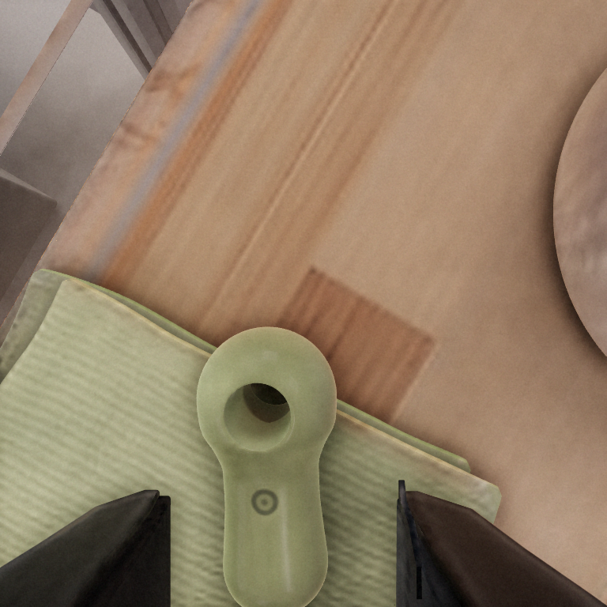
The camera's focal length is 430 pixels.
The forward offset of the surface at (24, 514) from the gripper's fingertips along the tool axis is 11 mm.
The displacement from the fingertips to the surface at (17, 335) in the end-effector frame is 54 mm to the left, 36 mm up and 14 mm forward.
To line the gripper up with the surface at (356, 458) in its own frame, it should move 14 mm to the right and 12 mm up.
